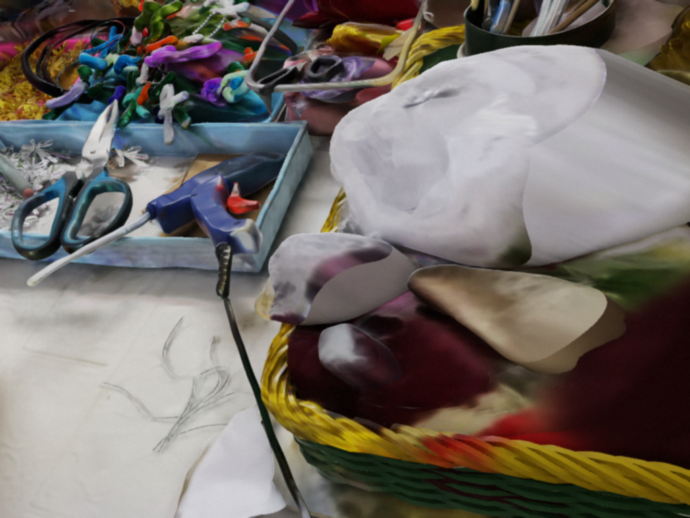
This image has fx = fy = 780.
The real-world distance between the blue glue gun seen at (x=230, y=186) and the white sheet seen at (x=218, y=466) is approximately 231 mm.
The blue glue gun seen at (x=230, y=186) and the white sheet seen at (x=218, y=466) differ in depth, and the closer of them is the white sheet.
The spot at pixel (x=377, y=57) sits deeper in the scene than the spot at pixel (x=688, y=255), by 232 mm.
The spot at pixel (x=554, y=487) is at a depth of 345 mm.
